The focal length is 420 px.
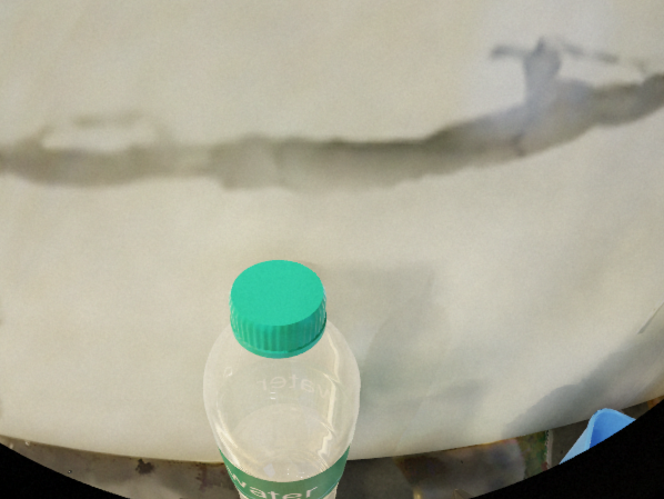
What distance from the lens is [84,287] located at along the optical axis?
0.482 feet

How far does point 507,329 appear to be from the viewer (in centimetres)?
19.0

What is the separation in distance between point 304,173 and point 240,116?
27 mm

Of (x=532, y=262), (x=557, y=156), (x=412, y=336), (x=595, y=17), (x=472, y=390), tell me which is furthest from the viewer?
(x=472, y=390)

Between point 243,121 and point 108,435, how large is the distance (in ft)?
0.773

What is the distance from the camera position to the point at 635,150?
0.428 feet

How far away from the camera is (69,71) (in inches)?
3.73

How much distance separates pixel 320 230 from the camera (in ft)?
0.462

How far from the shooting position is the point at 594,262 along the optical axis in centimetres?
16.7

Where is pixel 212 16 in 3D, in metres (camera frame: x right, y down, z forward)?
(-0.030, -0.060, 0.093)

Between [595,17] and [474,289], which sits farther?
[474,289]

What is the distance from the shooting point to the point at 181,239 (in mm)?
137

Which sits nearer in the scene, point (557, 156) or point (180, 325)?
point (557, 156)

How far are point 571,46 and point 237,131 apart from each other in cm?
10.7

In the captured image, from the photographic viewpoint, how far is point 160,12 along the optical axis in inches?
3.54

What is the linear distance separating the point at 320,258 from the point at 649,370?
0.975 feet

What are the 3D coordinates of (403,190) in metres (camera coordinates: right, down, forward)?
(0.023, -0.019, 0.134)
